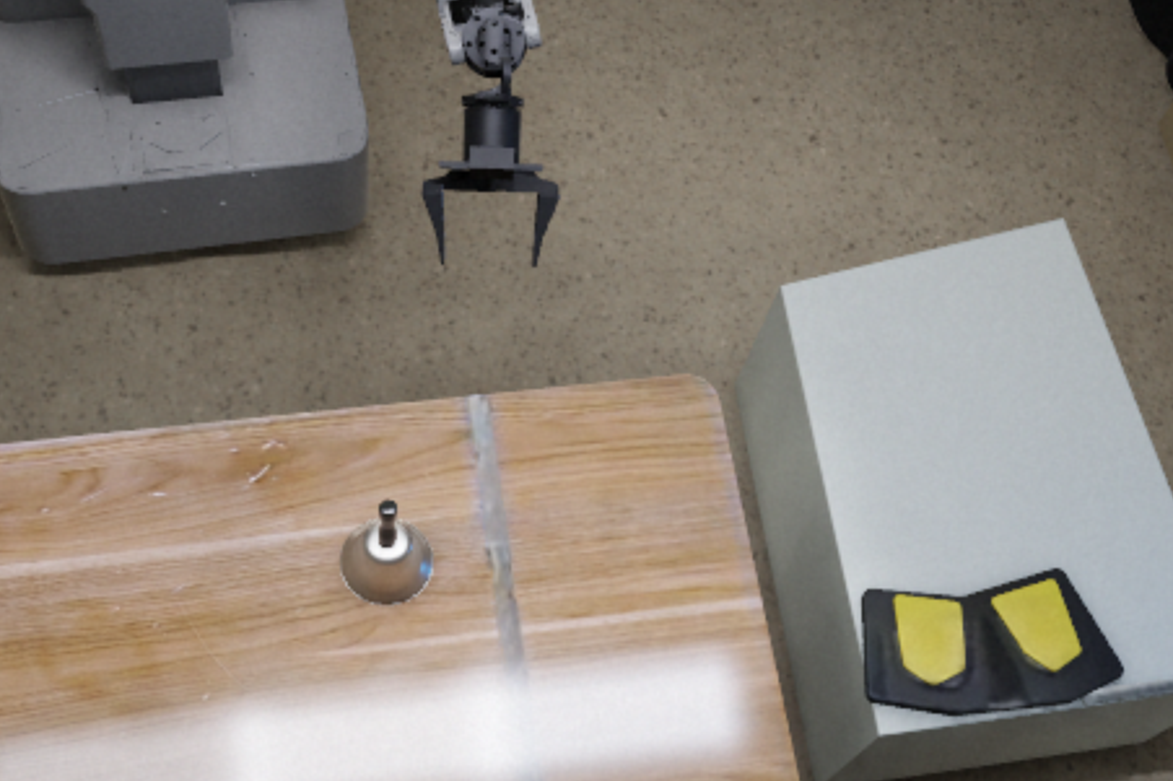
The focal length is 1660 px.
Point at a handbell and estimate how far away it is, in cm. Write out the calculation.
Pixel: (374, 559)
Edge pixels: (355, 529), (420, 593)
Size in pixels = √((420 − 355)² + (593 − 529)²) = 91 px
Actual size ≈ 7.7 cm
Depth = focal length × actual size / size in pixels = 1660 × 7.7 / 91 = 140.5 cm
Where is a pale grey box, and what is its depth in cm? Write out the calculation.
Pixel: (914, 416)
Edge pixels: (915, 254), (1035, 757)
Size in pixels = √((1035 − 915)² + (757 − 254)²) = 517 px
Actual size ≈ 68.8 cm
Depth = focal length × actual size / size in pixels = 1660 × 68.8 / 517 = 220.9 cm
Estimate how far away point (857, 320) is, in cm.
219.5
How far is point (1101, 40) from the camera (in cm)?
284.6
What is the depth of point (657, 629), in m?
1.398
